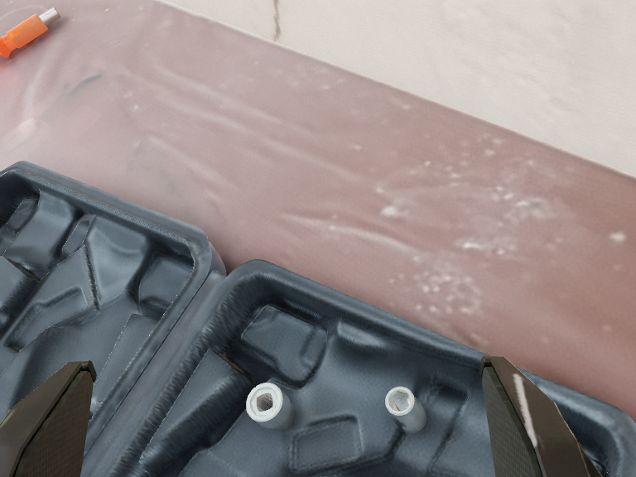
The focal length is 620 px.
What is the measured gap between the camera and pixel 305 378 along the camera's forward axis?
0.276 metres

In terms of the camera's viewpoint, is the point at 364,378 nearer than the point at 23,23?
Yes

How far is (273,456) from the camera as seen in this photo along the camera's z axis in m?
0.262

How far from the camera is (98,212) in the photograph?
1.161ft

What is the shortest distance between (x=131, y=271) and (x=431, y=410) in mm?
176

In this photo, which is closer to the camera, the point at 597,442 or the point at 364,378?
the point at 597,442

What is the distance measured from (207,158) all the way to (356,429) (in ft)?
0.635

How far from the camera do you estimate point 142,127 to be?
1.360ft

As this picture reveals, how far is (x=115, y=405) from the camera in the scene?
27.7 centimetres

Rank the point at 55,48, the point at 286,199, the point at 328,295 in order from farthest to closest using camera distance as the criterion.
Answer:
the point at 55,48
the point at 286,199
the point at 328,295

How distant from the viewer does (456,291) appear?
0.922ft

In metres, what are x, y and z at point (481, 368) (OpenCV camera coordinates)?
(0.035, 0.028, 0.133)

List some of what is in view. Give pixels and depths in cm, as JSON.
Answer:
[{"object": "orange flexible shaft", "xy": [38, 23], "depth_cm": 51.0}, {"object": "small socket", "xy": [409, 414], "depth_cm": 23.4}]

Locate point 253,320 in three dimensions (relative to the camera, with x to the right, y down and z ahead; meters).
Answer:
(-0.031, 0.039, 0.300)

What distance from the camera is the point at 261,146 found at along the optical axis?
36.9cm

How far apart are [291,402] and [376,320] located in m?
0.054

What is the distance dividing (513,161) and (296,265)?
0.119 meters

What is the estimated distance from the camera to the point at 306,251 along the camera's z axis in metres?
0.319
